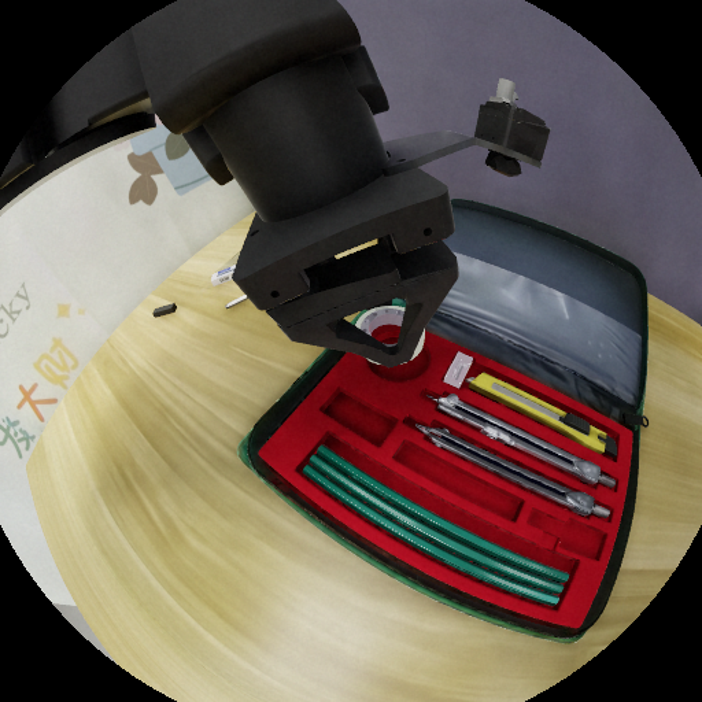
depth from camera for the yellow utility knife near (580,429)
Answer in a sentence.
The depth of the yellow utility knife near (580,429) is 0.132 meters.
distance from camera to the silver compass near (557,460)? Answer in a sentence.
The z-distance from the camera to the silver compass near (557,460) is 0.125 meters.
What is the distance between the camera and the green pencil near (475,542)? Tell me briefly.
The green pencil near (475,542) sits 0.108 meters from the camera.
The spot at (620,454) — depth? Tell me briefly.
The spot at (620,454) is at a depth of 0.113 meters.
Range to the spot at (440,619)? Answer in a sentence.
The spot at (440,619) has a depth from the camera of 0.092 meters.
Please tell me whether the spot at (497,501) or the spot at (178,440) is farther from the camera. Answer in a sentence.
Comparing the spot at (178,440) and the spot at (497,501), the more distant object is the spot at (178,440).
